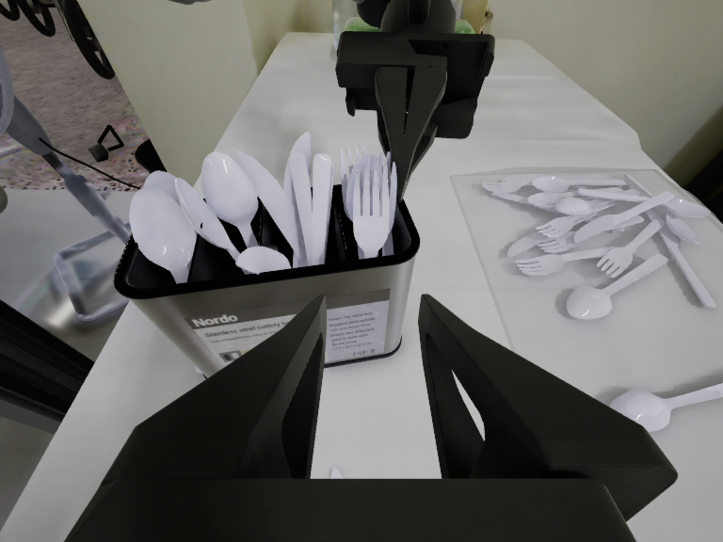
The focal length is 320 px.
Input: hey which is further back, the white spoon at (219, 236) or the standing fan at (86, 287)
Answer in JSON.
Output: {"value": "standing fan"}
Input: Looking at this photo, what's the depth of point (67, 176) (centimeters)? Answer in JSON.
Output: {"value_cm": 87.1}
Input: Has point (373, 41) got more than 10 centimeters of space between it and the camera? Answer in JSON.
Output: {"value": true}
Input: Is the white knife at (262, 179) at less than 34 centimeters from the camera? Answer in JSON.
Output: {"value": true}
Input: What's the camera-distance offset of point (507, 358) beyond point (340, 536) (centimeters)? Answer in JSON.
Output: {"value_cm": 3.2}
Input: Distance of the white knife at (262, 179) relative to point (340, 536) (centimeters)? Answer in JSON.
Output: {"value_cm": 21.4}
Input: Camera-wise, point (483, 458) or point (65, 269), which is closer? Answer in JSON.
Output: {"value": "point (483, 458)"}
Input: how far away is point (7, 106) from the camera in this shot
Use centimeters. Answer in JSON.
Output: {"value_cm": 58.5}
